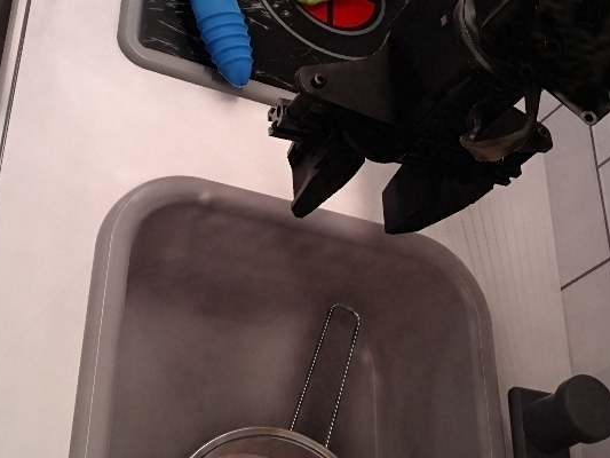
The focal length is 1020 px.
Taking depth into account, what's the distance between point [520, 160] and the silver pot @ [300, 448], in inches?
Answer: It's about 5.9 inches.
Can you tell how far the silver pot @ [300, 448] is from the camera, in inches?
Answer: 16.6 inches, roughly.
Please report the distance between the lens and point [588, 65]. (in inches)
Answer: Roughly 11.2 inches.
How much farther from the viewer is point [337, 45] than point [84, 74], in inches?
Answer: Just about 2.7 inches.
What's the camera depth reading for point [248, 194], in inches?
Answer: Close to 16.8 inches.
